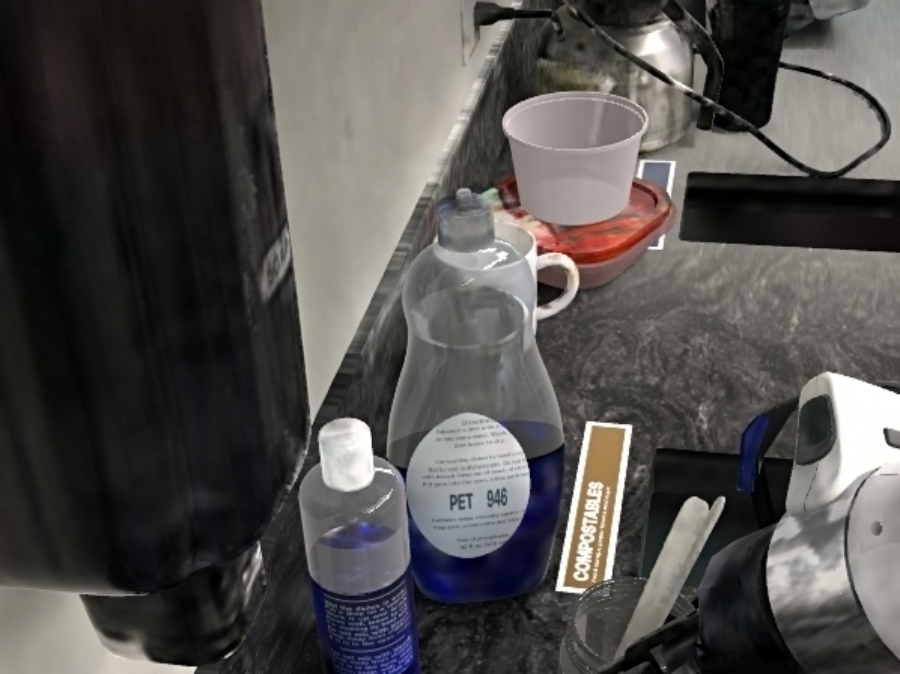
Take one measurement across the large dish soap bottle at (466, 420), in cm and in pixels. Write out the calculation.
True size ~ 9.9 cm
Edges: (388, 428), (559, 412)
Size in the image = sqrt((559 - 388)**2 + (428 - 412)**2) = 172 px
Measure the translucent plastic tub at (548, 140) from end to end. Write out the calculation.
True size ~ 10.4 cm
Edges: (511, 158), (636, 158)
Size in the image = 636 - 511 = 125 px
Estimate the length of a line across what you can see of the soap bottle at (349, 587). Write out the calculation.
True size ~ 5.5 cm
Edges: (311, 592), (412, 581)
Size in the image = sqrt((412 - 311)**2 + (592 - 581)**2) = 102 px
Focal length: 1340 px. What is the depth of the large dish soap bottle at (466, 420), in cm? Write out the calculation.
Depth = focal length * true size / size in the image = 1340 * 9.9 / 172 = 77.1 cm
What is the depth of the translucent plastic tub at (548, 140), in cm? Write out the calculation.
Depth = focal length * true size / size in the image = 1340 * 10.4 / 125 = 111.5 cm
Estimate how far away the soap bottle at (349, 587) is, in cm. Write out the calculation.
Depth = focal length * true size / size in the image = 1340 * 5.5 / 102 = 72.3 cm
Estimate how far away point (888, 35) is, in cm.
156.8
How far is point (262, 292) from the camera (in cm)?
36.4
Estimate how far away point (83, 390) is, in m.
0.343
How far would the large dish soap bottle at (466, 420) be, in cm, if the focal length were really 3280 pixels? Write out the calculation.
Depth = focal length * true size / size in the image = 3280 * 9.9 / 172 = 188.8 cm
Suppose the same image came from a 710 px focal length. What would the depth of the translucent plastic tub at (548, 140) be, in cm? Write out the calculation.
Depth = focal length * true size / size in the image = 710 * 10.4 / 125 = 59.1 cm
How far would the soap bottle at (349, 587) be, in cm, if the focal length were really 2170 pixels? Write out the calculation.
Depth = focal length * true size / size in the image = 2170 * 5.5 / 102 = 117.0 cm
